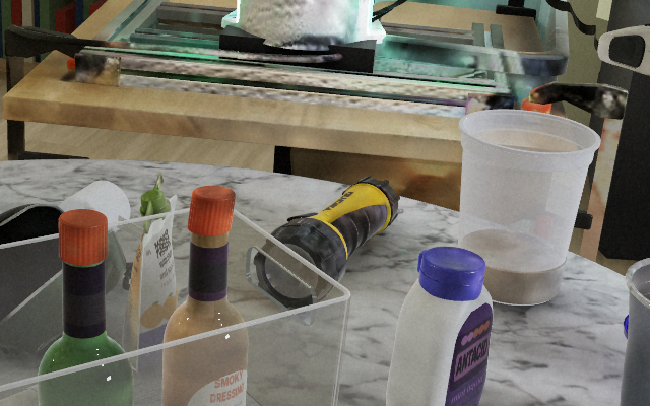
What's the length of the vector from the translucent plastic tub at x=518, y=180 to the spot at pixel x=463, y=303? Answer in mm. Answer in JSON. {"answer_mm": 233}
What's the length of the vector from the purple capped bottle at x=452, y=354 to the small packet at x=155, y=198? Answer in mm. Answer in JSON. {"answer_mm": 230}
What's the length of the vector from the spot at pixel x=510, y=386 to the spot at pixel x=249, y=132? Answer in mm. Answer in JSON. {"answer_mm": 453}
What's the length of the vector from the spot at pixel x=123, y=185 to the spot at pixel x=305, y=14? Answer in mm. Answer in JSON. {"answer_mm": 271}
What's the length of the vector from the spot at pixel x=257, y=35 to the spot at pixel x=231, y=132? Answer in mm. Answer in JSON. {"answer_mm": 129}
